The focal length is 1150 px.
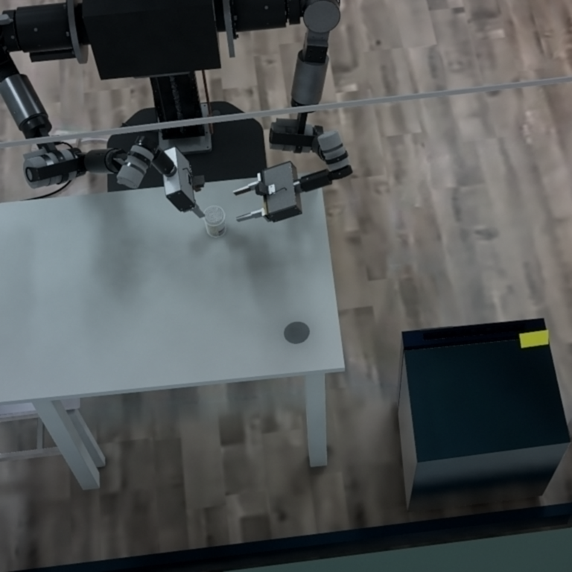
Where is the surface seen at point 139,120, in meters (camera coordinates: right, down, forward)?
(-0.491, -0.556, 3.868)

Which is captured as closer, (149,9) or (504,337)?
(149,9)

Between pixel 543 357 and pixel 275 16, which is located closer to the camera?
pixel 275 16

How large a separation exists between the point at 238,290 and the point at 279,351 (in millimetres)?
211

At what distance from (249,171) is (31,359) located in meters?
1.097

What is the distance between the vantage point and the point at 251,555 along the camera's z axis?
3.411 meters

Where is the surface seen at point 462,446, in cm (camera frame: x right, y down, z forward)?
(47.5, 43.3, 311.1)

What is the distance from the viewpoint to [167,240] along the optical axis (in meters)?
3.133

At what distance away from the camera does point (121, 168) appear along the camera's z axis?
2837mm

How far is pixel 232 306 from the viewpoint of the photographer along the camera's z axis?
9.932 feet

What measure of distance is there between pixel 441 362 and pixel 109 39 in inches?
49.54

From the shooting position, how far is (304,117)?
3.180 m

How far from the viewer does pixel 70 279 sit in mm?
3086

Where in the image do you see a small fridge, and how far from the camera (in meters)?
(502, 388), 3.184 meters

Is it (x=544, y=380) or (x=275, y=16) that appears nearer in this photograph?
(x=275, y=16)

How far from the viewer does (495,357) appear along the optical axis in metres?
3.226

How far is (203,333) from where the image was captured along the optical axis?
2.993m

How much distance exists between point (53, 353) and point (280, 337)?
587 millimetres
